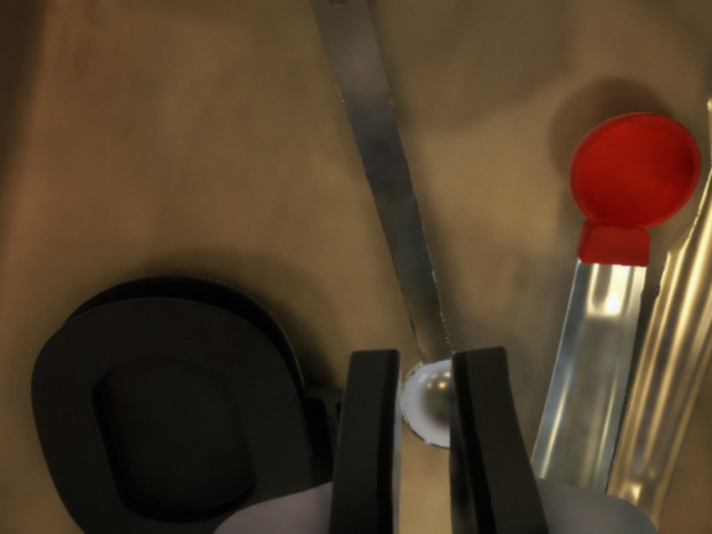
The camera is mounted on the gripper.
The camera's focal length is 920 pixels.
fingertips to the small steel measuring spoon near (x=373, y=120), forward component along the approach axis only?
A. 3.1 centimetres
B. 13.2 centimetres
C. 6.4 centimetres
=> C
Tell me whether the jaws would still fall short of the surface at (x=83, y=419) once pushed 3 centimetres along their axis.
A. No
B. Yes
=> B
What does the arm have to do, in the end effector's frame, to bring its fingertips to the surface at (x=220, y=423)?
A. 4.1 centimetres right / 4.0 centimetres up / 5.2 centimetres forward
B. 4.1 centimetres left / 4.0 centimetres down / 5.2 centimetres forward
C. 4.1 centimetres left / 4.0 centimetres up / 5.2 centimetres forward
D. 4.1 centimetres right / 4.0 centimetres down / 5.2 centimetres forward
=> B
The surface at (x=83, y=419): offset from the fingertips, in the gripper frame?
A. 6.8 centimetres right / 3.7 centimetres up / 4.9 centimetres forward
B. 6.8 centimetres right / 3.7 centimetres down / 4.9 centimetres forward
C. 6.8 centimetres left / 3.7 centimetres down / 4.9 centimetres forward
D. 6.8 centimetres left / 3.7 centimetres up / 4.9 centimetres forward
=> C
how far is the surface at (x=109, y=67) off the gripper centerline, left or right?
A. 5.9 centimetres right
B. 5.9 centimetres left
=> B
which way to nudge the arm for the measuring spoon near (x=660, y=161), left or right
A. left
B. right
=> B
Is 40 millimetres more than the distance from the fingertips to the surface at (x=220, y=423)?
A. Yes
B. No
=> B
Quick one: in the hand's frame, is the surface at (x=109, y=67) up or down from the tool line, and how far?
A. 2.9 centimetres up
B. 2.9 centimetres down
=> A
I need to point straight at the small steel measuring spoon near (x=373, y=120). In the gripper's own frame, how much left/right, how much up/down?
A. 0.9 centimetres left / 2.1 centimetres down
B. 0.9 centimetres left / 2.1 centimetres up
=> B
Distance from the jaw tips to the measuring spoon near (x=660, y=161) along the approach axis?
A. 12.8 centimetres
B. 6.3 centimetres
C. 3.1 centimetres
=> B
